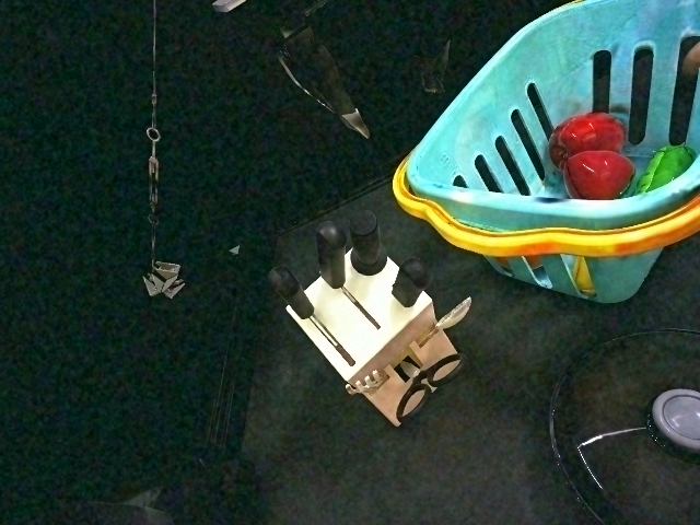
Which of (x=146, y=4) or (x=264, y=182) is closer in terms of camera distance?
(x=146, y=4)

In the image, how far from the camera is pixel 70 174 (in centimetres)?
50.7

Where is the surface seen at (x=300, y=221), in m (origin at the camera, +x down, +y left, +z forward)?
(-0.060, 0.073, 0.564)

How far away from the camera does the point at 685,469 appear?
0.568 feet

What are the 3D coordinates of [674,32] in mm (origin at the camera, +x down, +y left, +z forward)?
(-175, -247, 292)

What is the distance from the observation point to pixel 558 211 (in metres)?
0.20

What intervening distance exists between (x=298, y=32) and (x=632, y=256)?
23.1cm

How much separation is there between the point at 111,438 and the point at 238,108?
0.41m

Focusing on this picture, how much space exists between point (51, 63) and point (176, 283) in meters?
0.32

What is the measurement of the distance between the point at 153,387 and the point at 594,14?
0.60 m

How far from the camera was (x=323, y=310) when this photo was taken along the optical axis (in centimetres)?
23.6

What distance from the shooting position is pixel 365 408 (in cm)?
32.3

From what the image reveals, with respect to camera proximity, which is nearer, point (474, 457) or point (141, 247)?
point (474, 457)

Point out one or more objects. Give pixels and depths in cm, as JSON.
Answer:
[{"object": "black handled scissors", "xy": [417, 387], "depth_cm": 23.8}, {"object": "red round food", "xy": [611, 171], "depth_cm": 30.3}, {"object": "black handled knife", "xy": [301, 306], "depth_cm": 20.3}, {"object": "toy spoon", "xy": [464, 306], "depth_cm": 21.8}]

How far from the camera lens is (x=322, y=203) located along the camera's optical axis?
54.2 centimetres

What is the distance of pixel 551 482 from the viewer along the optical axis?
23.2cm

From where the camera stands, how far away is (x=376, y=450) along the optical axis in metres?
0.30

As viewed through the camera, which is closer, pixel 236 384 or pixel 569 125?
pixel 569 125
